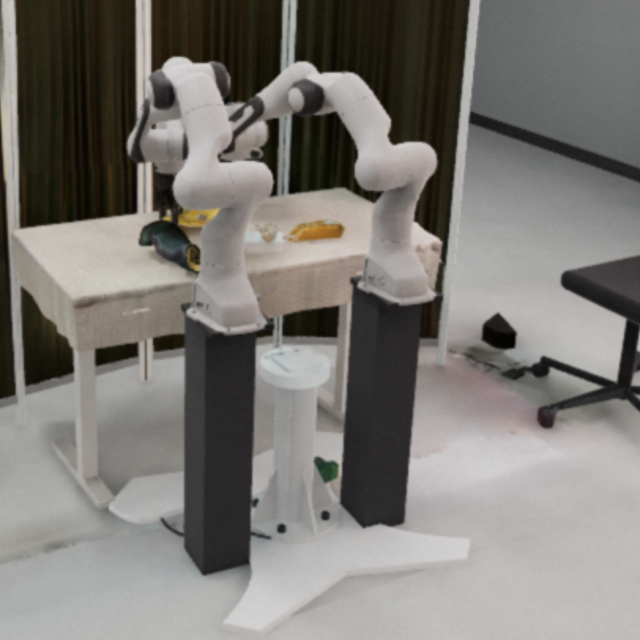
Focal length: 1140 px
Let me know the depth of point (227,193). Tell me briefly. I'd say 2.73 meters.
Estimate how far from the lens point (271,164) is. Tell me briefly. 4.02 meters, roughly.
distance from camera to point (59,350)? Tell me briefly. Roughly 3.83 meters.
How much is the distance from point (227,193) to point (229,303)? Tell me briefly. Roughly 0.27 meters in a straight line.
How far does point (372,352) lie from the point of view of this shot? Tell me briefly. It's 3.13 meters away.
